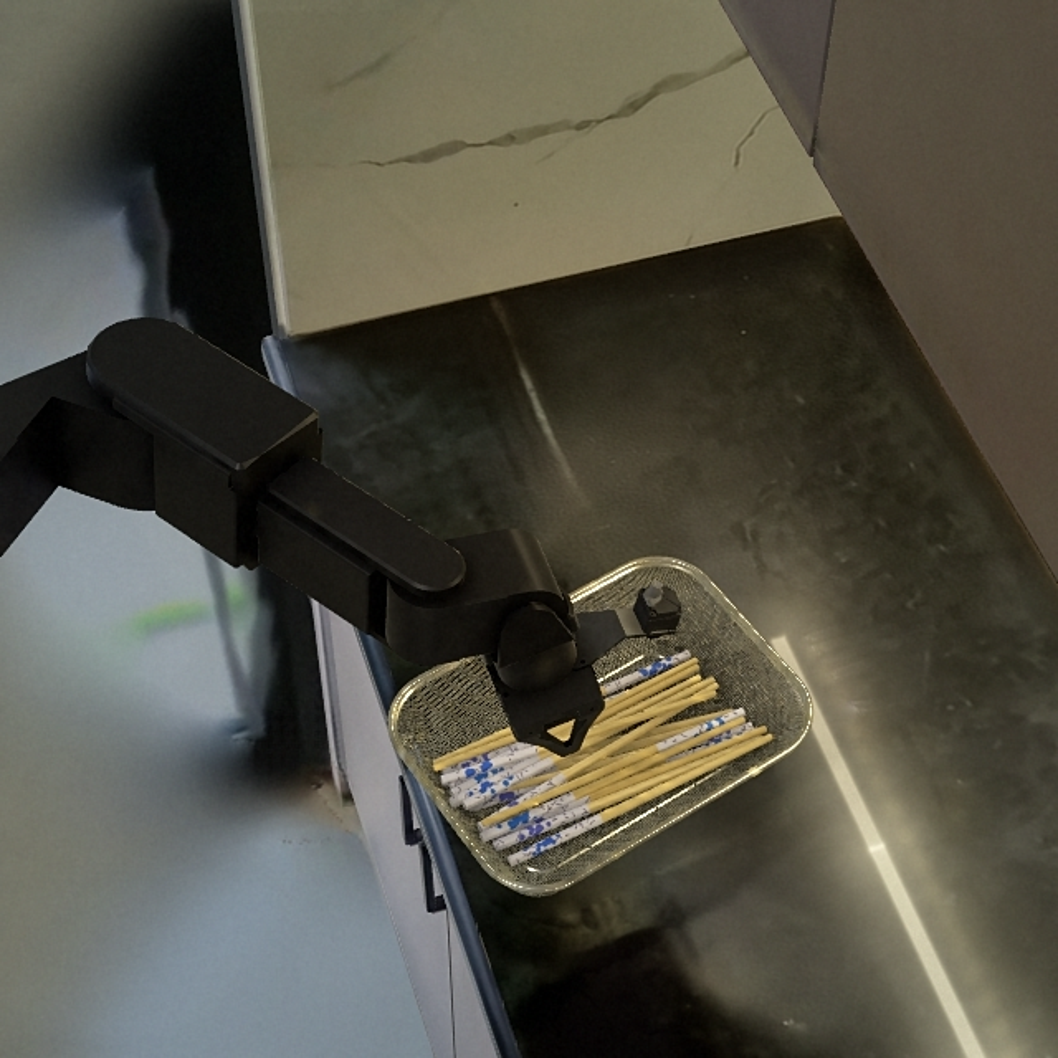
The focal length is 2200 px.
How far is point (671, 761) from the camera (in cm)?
169.7
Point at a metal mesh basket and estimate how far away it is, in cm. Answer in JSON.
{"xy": [483, 855], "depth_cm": 159.4}
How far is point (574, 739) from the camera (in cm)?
157.4
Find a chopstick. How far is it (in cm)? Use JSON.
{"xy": [633, 759], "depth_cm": 169.0}
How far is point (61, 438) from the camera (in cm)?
152.0
